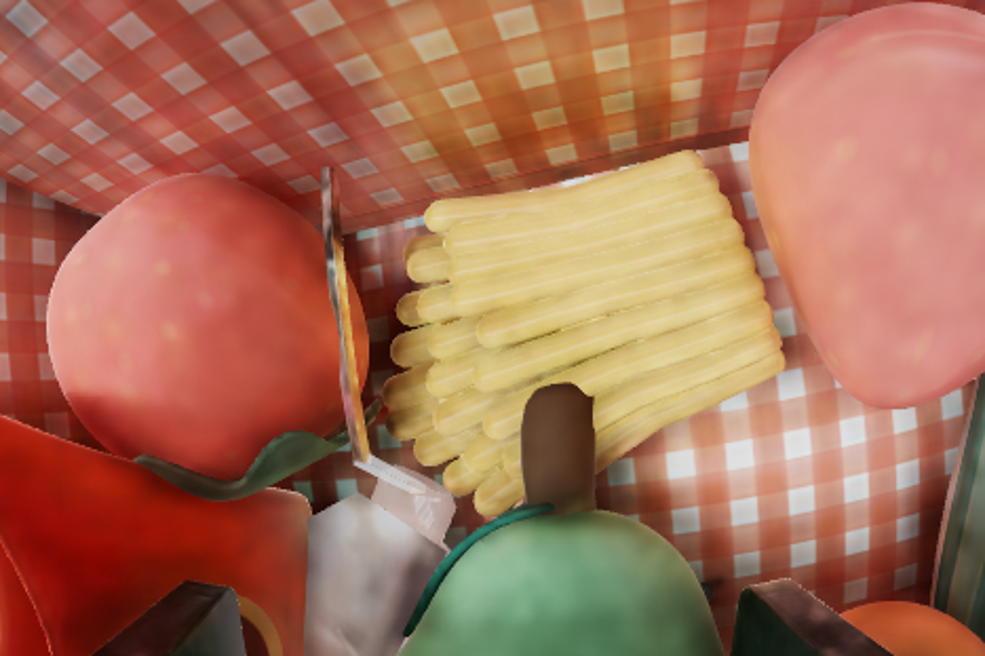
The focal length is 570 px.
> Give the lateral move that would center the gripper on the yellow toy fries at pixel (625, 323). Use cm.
1.9 cm right, roughly.
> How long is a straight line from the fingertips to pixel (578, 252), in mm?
My estimate: 58 mm.
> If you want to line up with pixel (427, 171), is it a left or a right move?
Left, judging by the image.
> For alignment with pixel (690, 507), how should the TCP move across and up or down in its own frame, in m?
It's 0.035 m right and 0.012 m up.
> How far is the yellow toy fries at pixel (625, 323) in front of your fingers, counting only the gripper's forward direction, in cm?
Around 1.0 cm forward.
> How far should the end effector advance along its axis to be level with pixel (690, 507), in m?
0.022 m forward.
